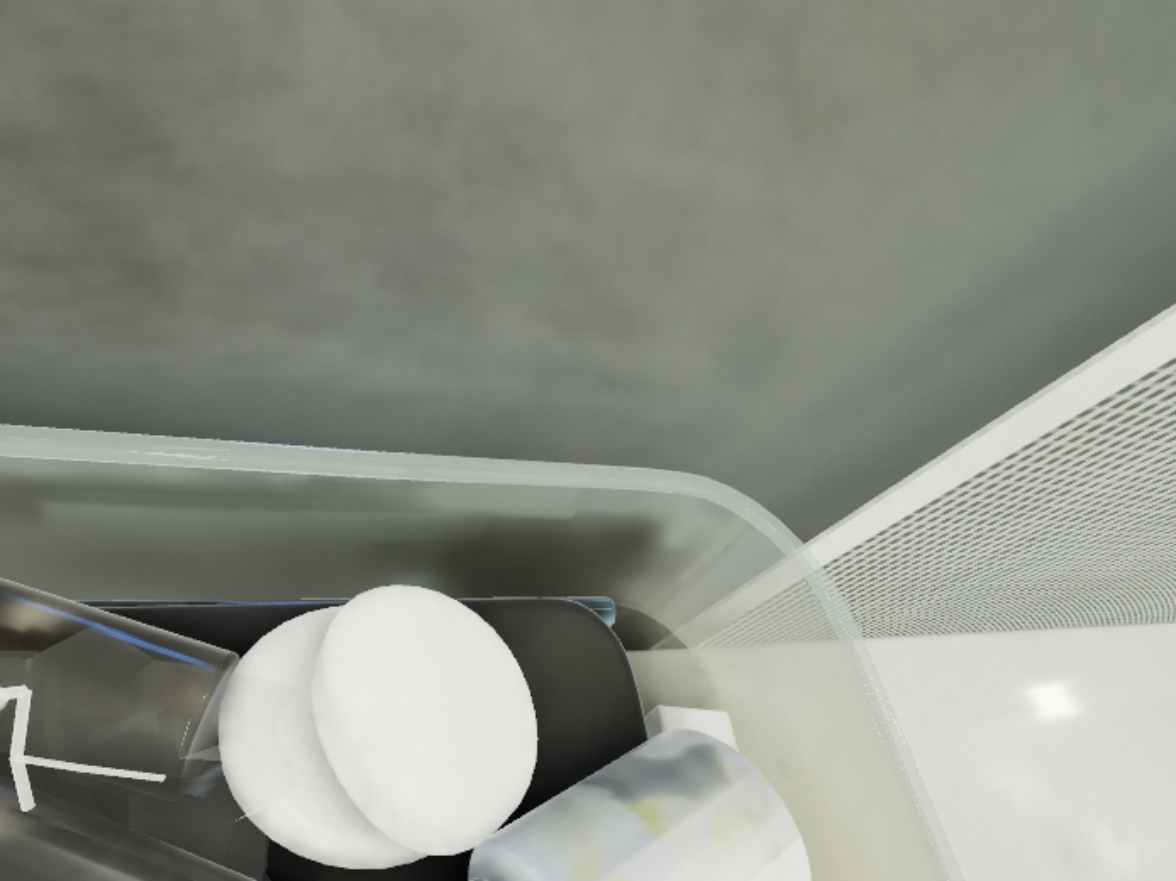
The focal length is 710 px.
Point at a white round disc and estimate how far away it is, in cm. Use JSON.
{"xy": [449, 753], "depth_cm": 9.2}
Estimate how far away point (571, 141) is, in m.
0.081
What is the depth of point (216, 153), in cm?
7.8
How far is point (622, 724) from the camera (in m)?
0.138
